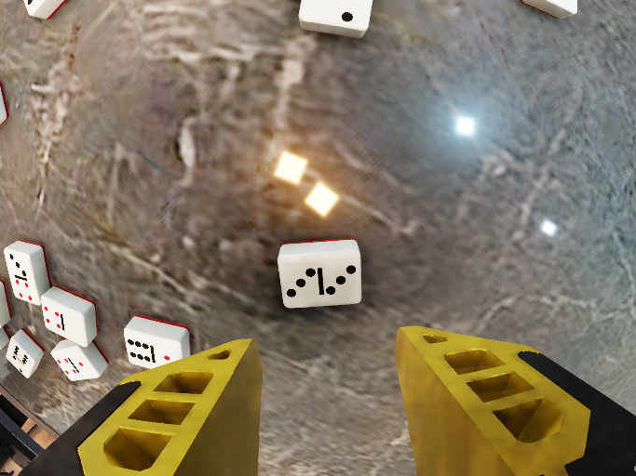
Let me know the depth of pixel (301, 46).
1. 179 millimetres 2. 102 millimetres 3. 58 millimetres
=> 2.
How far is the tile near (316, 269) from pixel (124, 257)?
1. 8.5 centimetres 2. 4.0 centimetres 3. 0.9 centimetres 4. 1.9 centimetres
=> 1.
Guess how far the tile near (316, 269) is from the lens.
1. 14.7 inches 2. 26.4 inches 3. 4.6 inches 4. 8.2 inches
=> 3.
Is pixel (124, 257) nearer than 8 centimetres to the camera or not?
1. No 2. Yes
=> 1.
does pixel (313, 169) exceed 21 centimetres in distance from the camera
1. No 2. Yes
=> 1.
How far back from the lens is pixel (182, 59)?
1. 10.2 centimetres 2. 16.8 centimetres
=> 1.
